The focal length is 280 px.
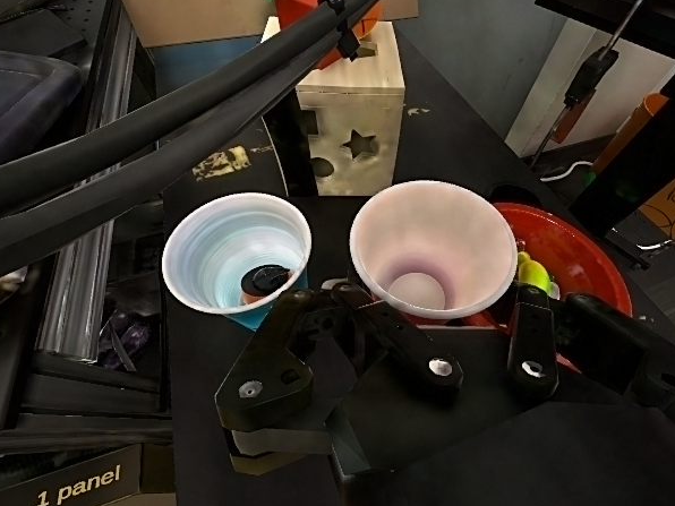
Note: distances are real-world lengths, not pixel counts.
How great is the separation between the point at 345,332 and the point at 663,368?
0.346 feet

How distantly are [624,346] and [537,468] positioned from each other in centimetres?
9.0

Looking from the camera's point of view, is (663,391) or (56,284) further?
(56,284)

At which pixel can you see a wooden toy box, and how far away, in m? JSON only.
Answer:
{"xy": [372, 140], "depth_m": 0.313}

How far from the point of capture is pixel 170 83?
54.4cm

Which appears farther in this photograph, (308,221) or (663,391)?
(308,221)

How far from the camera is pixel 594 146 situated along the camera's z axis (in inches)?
55.78

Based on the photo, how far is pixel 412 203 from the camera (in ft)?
0.513

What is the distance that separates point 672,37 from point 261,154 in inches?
18.45

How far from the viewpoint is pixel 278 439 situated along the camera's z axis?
0.073m

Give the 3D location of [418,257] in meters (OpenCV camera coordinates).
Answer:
(0.061, 0.004, 0.196)

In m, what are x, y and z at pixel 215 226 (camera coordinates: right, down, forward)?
(-0.090, -0.019, 0.235)

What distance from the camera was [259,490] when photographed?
0.722 feet

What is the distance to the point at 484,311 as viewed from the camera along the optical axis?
279mm

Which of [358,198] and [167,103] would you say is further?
[358,198]

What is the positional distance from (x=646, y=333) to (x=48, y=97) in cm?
46.2

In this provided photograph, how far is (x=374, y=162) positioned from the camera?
0.331 m

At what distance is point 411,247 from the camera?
0.188 metres
